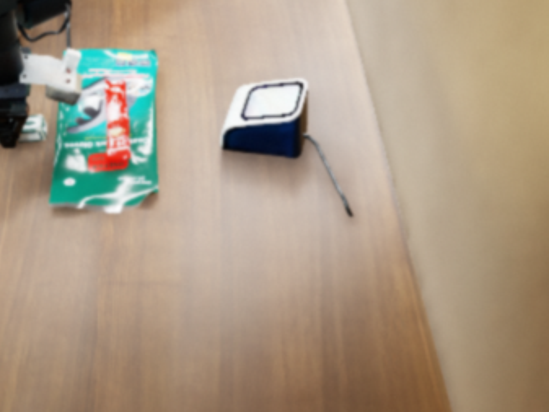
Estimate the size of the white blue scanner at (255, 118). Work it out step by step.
Physical size ≈ 11.1 cm
Endpoints: (226, 118), (307, 118)
Size in the image = 307 - 226 = 81 px
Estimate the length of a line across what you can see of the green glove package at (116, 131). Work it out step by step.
Physical size ≈ 13.5 cm
Endpoints: (57, 131), (155, 131)
Size in the image = 155 - 57 = 98 px
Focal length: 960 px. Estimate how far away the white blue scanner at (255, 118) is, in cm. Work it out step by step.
Distance = focal length × physical size / size in the image = 960 × 11.1 / 81 = 131.6 cm
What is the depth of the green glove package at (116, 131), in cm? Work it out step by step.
Distance = focal length × physical size / size in the image = 960 × 13.5 / 98 = 132.2 cm
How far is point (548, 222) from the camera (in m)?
0.781
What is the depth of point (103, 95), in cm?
138.0
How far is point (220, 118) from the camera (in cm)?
140.2
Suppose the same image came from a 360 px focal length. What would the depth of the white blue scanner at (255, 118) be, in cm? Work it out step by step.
Distance = focal length × physical size / size in the image = 360 × 11.1 / 81 = 49.3 cm
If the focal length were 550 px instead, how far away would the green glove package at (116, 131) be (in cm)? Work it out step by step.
Distance = focal length × physical size / size in the image = 550 × 13.5 / 98 = 75.8 cm
